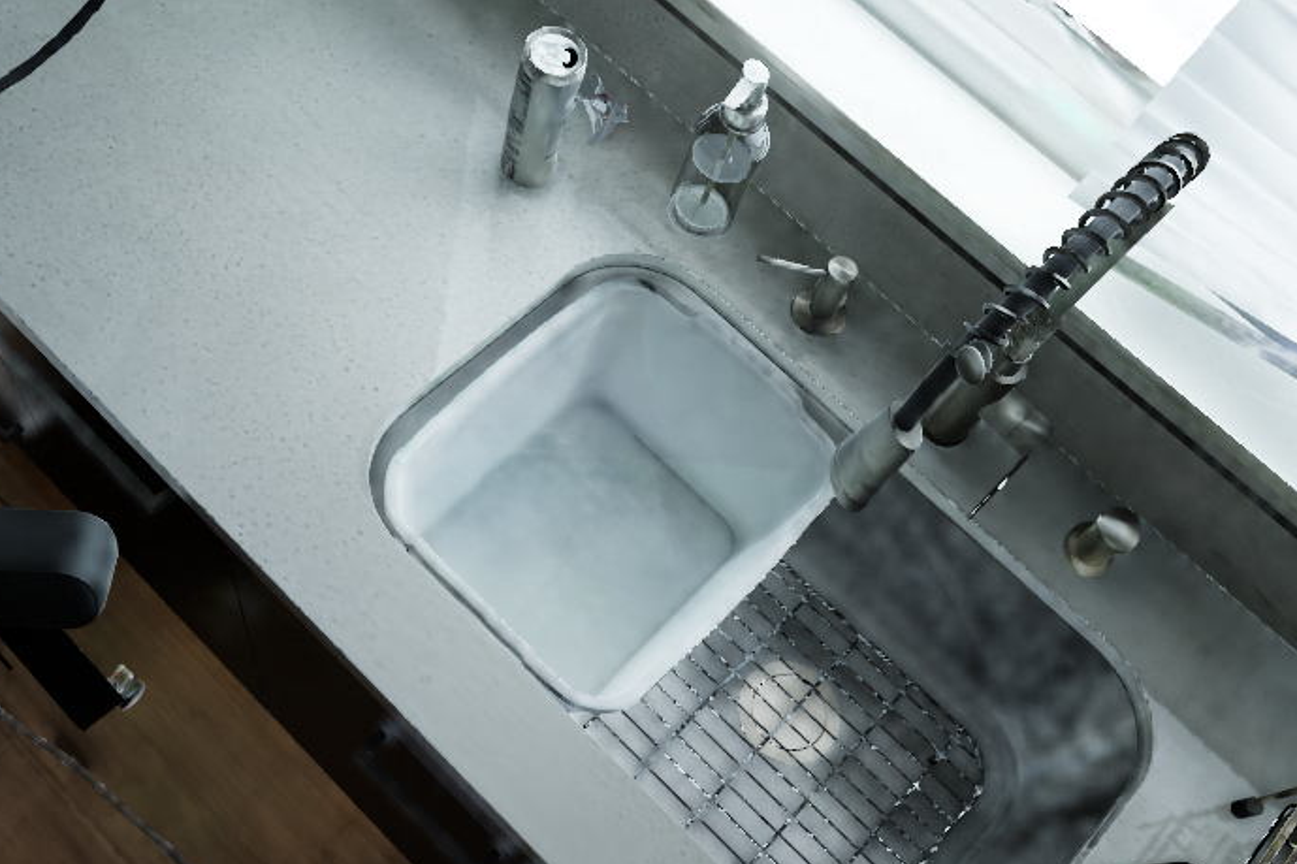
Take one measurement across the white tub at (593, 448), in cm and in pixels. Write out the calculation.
Real size ≈ 31.8 cm
Opposite edges: (493, 364), (735, 606)
Size in the image = √((735 − 493)² + (606 − 364)²) = 342 px
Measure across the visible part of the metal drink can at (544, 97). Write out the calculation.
Real size ≈ 15.6 cm
Opposite edges: (522, 188), (562, 28)
Size in the image = √((562 − 522)² + (188 − 28)²) = 165 px
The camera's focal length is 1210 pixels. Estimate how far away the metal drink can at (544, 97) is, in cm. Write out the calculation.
Depth = focal length × real size ÷ size in the image = 1210 × 15.6 ÷ 165 = 114.4 cm
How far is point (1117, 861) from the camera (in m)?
1.009
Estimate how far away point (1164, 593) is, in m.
1.106
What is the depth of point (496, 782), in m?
0.967
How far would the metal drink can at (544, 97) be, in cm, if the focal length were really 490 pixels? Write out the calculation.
Depth = focal length × real size ÷ size in the image = 490 × 15.6 ÷ 165 = 46.3 cm
